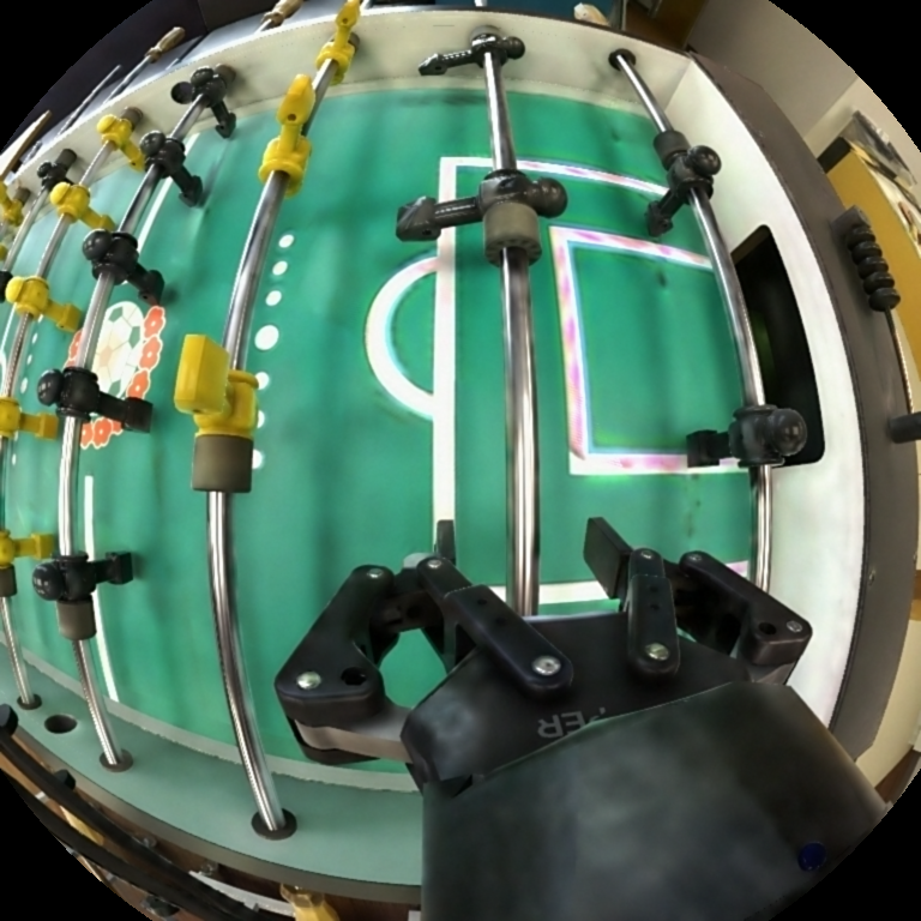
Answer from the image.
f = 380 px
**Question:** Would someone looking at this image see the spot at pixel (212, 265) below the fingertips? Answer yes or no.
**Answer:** no

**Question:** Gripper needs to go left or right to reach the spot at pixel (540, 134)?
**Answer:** right

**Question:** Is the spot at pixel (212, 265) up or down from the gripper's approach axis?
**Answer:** up

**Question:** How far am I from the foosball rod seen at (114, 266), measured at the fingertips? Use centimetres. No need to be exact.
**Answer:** 33 cm

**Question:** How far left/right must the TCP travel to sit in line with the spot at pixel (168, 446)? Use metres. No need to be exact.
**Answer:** 0.26 m to the left

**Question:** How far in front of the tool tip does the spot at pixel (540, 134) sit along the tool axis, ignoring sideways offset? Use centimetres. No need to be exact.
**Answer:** 20 cm

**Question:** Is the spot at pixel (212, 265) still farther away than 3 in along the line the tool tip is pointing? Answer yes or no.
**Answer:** yes

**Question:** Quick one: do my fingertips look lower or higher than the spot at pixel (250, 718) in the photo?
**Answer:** higher

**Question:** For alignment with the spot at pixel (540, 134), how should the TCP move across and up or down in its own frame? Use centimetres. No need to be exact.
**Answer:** 6 cm to the right; 32 cm up

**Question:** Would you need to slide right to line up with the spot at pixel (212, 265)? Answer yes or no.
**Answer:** no

